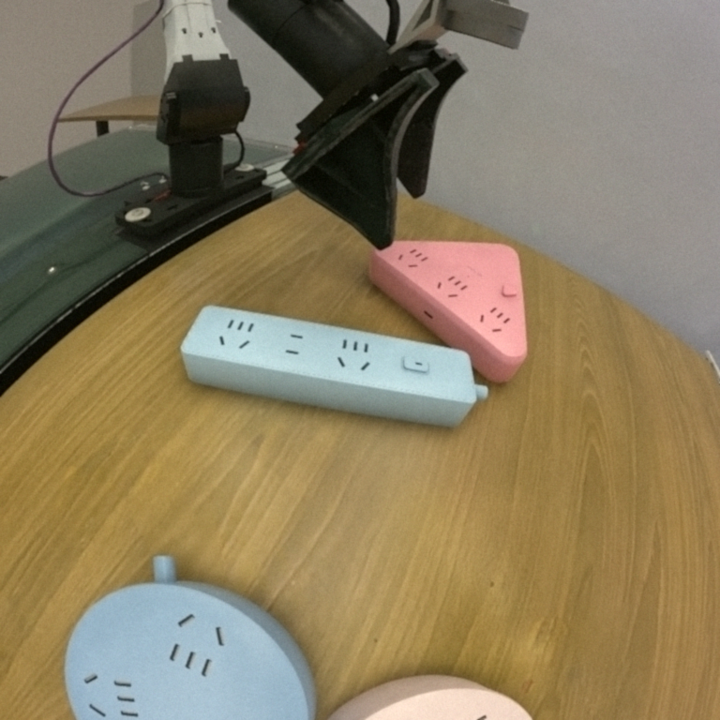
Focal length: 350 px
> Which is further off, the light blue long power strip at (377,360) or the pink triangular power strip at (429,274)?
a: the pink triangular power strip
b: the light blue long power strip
a
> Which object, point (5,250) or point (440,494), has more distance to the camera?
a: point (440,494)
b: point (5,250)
b
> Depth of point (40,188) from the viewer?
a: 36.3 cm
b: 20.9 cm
a
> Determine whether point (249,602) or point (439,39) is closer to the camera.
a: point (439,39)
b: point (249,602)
b
